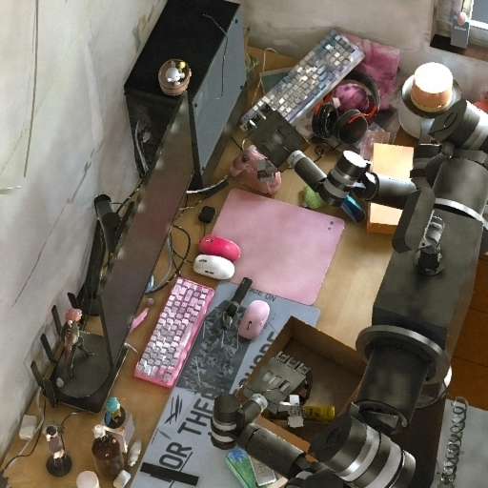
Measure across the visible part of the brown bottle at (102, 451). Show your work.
Actual size ≈ 7.4 cm
Opposite edges: (92, 454), (120, 447)
Size in the image = √((120 − 92)² + (454 − 447)²) = 29 px
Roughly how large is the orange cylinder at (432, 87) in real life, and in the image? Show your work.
Actual size ≈ 12.3 cm
Opposite edges: (432, 62), (432, 106)
Size in the image = 106 − 62 = 44 px
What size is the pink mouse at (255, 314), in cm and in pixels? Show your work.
Actual size ≈ 11.6 cm
Opposite edges: (244, 337), (262, 301)
Size in the image = √((262 − 244)² + (337 − 301)²) = 40 px
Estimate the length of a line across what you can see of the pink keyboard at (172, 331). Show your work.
Actual size ≈ 11.0 cm
Opposite edges: (155, 324), (192, 340)
Size in the image = √((192 − 155)² + (340 − 324)²) = 40 px
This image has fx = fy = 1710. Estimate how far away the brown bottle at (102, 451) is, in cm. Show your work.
Distance from the camera = focal length × actual size / size in the image = 1710 × 7.4 / 29 = 436.3 cm
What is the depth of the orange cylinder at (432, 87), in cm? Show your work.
Distance from the camera = focal length × actual size / size in the image = 1710 × 12.3 / 44 = 478.0 cm
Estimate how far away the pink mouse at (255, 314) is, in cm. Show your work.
Distance from the camera = focal length × actual size / size in the image = 1710 × 11.6 / 40 = 495.9 cm
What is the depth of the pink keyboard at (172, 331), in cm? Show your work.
Distance from the camera = focal length × actual size / size in the image = 1710 × 11.0 / 40 = 470.2 cm
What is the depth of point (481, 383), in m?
5.385
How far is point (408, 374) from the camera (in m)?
3.760
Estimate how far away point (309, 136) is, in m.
4.977
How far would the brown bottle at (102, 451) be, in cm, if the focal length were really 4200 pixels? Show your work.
Distance from the camera = focal length × actual size / size in the image = 4200 × 7.4 / 29 = 1071.7 cm
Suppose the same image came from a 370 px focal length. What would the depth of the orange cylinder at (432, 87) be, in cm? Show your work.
Distance from the camera = focal length × actual size / size in the image = 370 × 12.3 / 44 = 103.4 cm
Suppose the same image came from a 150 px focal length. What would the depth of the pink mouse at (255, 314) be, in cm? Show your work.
Distance from the camera = focal length × actual size / size in the image = 150 × 11.6 / 40 = 43.5 cm
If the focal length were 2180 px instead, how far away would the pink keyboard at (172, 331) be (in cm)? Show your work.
Distance from the camera = focal length × actual size / size in the image = 2180 × 11.0 / 40 = 599.5 cm
